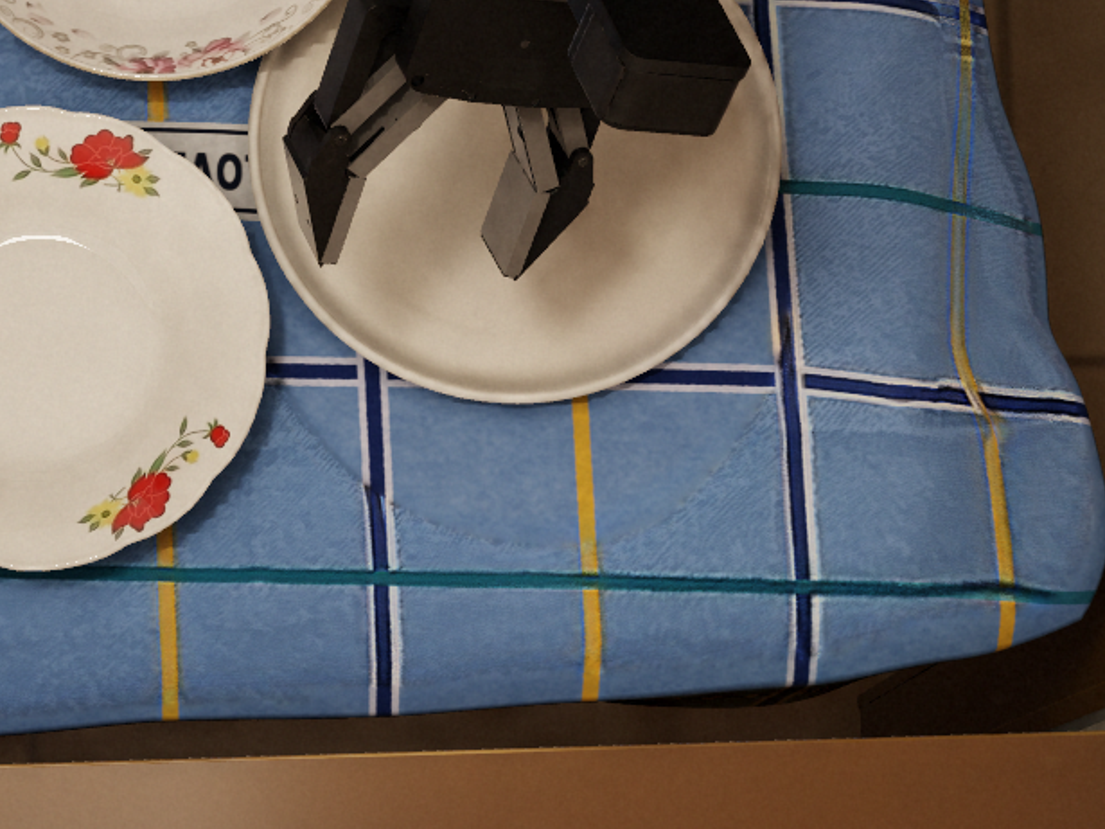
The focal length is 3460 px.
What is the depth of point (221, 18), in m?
1.360
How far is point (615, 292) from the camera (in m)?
1.354
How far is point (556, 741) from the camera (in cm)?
208.0
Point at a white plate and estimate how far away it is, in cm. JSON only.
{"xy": [40, 349], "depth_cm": 133.8}
